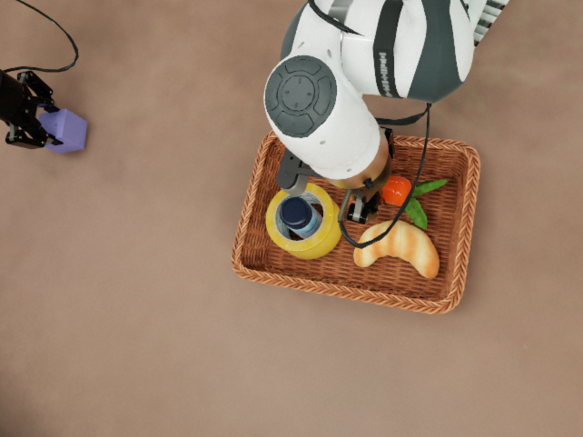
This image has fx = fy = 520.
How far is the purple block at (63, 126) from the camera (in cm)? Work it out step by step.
Real span ≈ 8.3 cm
Opposite edges: (60, 110), (68, 151)
Span in pixels = sqrt((68 - 60)^2 + (151 - 110)^2) = 42 px
Depth = focal length * real span / span in pixels = 520 * 8.3 / 42 = 102.8 cm
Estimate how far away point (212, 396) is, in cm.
78.8
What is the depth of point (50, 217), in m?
0.985
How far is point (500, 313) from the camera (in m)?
0.716
